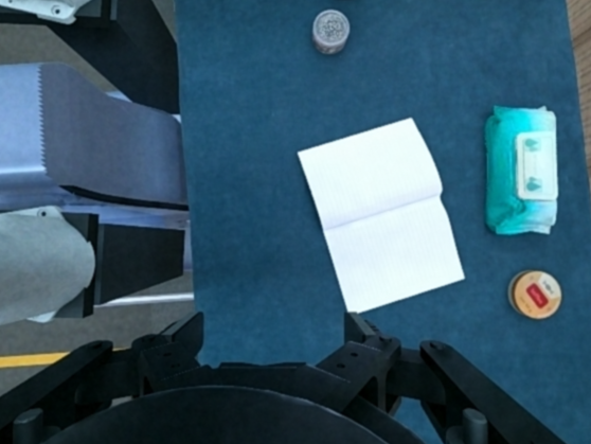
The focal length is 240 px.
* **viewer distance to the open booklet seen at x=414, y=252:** 418 millimetres
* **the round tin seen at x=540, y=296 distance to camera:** 411 millimetres
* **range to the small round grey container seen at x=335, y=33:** 422 millimetres
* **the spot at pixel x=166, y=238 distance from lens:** 627 millimetres
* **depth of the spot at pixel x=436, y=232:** 420 millimetres
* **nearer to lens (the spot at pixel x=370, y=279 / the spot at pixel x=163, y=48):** the spot at pixel x=370, y=279
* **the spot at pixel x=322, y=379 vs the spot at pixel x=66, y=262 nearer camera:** the spot at pixel x=322, y=379
